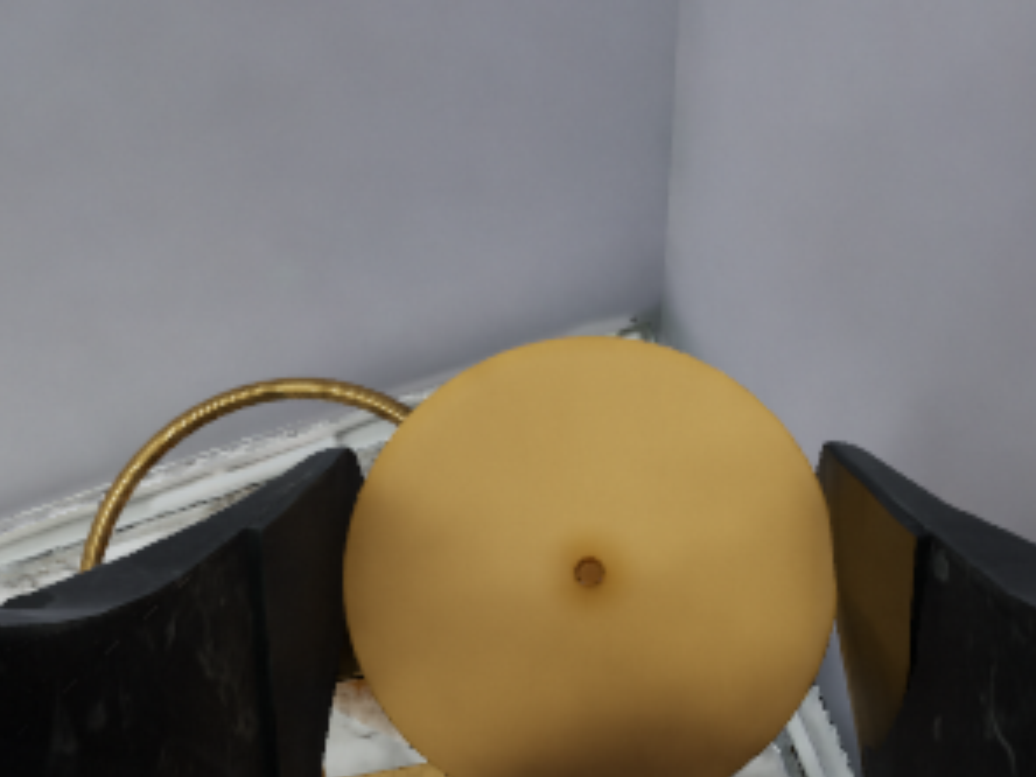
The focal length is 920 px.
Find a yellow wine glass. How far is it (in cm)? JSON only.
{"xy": [645, 516], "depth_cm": 14.1}
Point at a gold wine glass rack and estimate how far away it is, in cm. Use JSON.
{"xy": [334, 393], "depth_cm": 16.7}
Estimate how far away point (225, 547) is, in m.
0.102
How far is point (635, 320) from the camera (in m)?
0.566
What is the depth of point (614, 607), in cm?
13.7
